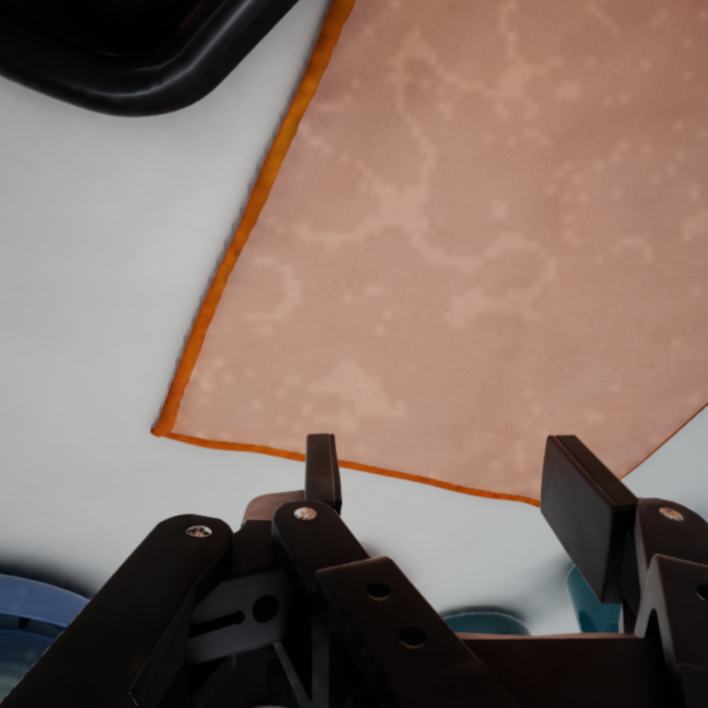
Query: The gripper needs to line up with pixel <23, 560>; what side-to-side move does that take?
Result: I'd say 21.2 centimeters to the left.
Query: Before grasping pixel <628, 39>, what lateral and vertical alignment move is needed?
Result: That's 7.1 centimeters to the right and 11.2 centimeters up.
Query: Is pixel <240, 163> on the left or right of the gripper as seen in the photo?
Result: Left for pixel <240, 163>.
Query: Forward gap along the gripper's pointing direction between gripper tips and pixel <628, 39>?
Result: I'd say 7.6 centimeters.
Query: Along the approach direction, how far is pixel <23, 560> past the fingertips?
Result: Approx. 20.2 centimeters.
Query: From the camera's perspective on the wrist, up or down to point at pixel <240, 163>?
Result: Shift up.
